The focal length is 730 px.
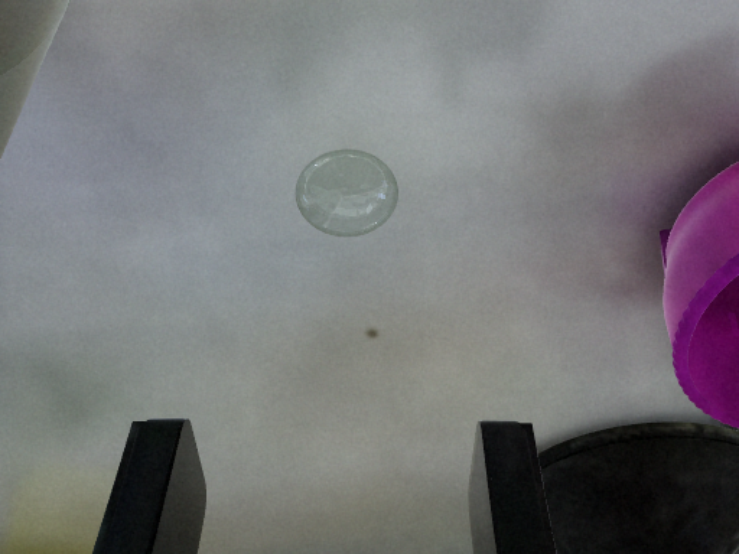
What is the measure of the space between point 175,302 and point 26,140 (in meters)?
0.05

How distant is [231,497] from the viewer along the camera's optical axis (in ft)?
0.77

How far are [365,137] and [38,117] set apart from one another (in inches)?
2.61

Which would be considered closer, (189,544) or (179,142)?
(189,544)

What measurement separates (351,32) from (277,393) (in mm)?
104

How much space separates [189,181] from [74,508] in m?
0.14

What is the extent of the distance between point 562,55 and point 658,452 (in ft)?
0.39

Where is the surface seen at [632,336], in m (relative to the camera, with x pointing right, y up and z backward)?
(0.066, -0.015, -0.183)

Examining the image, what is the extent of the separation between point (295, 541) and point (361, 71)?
6.85 inches

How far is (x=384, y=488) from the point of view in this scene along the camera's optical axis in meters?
0.23

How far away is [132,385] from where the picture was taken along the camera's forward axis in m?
0.20

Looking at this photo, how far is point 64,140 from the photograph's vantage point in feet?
0.50

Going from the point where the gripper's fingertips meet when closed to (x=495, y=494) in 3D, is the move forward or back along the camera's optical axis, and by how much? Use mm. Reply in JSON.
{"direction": "back", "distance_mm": 18}

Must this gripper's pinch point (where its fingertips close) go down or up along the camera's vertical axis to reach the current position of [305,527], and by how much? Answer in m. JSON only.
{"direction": "down", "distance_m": 0.058}

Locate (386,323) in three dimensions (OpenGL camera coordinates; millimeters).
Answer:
(4, -12, -183)

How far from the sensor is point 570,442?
208 mm

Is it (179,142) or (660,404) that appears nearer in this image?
(179,142)

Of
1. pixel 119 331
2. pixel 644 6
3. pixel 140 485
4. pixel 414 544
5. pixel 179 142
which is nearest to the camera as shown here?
pixel 140 485

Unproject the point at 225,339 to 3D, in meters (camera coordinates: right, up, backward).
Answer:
(-0.037, -0.016, -0.188)

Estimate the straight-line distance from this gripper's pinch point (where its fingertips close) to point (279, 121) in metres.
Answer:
0.07

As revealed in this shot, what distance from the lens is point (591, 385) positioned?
19.5cm

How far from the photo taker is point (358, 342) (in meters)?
0.19

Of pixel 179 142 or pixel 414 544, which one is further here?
pixel 414 544

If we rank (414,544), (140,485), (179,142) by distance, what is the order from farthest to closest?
(414,544) → (179,142) → (140,485)

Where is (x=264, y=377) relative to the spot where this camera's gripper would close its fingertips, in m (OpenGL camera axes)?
(-0.023, -0.001, -0.087)

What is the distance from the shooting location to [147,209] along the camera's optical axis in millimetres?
162

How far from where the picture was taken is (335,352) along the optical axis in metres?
0.19
